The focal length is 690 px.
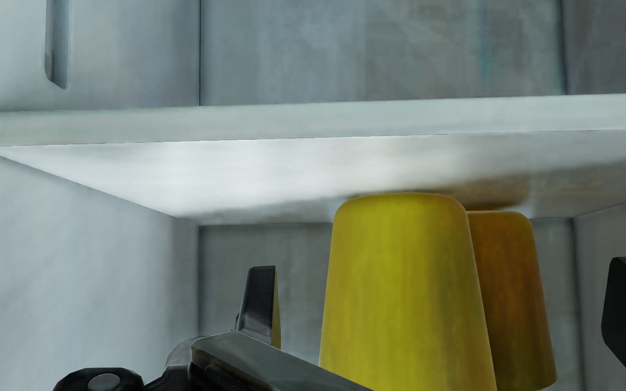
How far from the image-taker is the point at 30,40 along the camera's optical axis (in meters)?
0.212

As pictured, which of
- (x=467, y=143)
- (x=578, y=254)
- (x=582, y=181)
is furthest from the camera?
(x=578, y=254)

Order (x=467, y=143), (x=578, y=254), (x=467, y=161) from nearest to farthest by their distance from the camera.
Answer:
(x=467, y=143) → (x=467, y=161) → (x=578, y=254)

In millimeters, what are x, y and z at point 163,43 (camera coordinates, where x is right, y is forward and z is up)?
(-80, 367, 81)

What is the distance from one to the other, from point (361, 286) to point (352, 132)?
0.116m

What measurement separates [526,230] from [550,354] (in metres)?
0.062

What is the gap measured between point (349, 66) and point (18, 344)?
0.995 feet

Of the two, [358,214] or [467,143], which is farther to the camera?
[358,214]

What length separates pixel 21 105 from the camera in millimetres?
205

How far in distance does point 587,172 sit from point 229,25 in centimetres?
28.7

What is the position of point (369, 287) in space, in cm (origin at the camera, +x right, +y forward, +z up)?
(2.2, 27.3, -3.6)

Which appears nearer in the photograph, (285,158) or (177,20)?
(285,158)

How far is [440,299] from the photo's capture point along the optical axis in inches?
10.60

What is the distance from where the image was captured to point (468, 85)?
17.58 inches

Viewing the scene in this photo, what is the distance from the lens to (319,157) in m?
0.202

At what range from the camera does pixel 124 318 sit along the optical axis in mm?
294

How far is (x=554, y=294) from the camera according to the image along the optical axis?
1.403 ft

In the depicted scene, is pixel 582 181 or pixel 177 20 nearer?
pixel 582 181

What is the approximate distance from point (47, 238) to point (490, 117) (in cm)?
14.2

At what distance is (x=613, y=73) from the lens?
0.363 meters

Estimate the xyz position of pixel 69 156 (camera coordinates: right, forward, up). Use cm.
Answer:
(-6.8, 19.4, 1.1)

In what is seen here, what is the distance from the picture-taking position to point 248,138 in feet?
0.569

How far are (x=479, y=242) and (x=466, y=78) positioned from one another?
157mm
